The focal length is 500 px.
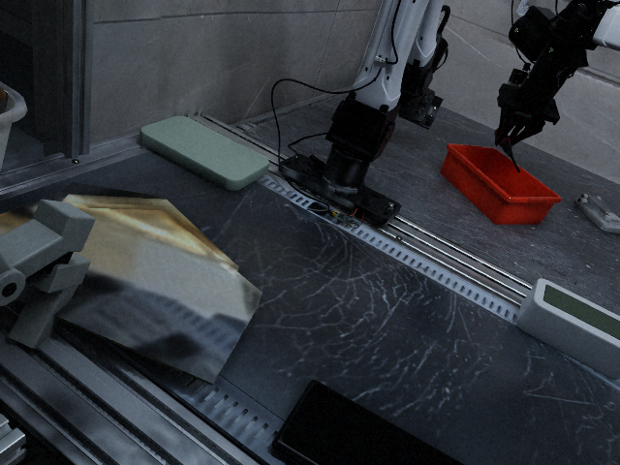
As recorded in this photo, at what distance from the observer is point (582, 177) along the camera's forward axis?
124.3cm

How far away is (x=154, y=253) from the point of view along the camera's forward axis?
21.22 inches

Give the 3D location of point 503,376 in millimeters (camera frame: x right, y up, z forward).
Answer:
(219, -163, 567)

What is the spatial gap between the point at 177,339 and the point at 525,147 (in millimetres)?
1148

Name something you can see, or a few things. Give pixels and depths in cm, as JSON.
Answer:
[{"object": "red bin", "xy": [501, 201], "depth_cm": 87.2}, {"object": "white plastic holder", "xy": [602, 218], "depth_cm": 101.7}, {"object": "white digital timer", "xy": [569, 310], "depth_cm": 62.5}, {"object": "light green flat case", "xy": [244, 165], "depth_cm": 76.4}]

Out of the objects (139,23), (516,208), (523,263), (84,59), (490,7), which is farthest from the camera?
(490,7)

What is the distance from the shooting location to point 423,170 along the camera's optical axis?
1.009 m

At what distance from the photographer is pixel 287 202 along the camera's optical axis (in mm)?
751

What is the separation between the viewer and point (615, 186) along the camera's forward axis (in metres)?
1.258

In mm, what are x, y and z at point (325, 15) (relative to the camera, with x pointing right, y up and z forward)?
(35, 506, 1172)

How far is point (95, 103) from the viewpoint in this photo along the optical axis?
2.348ft

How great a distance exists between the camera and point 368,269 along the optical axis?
0.666 m

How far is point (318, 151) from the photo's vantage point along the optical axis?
0.945 meters

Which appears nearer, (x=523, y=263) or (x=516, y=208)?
(x=523, y=263)

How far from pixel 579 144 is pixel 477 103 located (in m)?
0.290

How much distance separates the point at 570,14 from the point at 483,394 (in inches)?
23.04

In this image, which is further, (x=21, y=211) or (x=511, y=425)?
(x=21, y=211)

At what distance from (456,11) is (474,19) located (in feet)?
0.175
